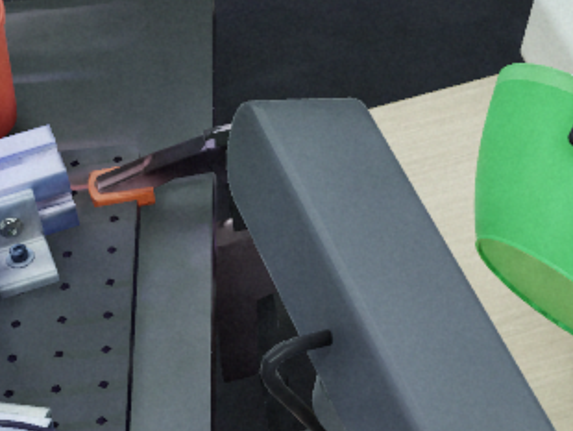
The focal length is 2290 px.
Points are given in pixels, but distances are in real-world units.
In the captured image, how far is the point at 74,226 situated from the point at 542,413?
2.689ft

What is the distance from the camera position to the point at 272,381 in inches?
20.91

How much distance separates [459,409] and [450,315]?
3.3cm

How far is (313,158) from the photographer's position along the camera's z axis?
572 mm

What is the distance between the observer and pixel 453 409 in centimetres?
50.3

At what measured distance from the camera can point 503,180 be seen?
0.97 metres

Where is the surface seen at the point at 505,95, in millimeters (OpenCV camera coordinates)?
(94, -52, 983)

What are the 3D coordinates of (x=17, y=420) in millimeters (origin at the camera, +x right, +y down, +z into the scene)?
(-133, 101, 1145)

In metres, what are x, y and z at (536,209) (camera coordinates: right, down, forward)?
(0.104, -0.002, 0.952)

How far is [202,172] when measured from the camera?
131.9cm

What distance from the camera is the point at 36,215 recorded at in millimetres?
1284

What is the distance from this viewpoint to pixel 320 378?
0.55 meters

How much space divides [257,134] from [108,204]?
745mm

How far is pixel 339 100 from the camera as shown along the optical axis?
596 mm

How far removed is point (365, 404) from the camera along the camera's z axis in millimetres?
523
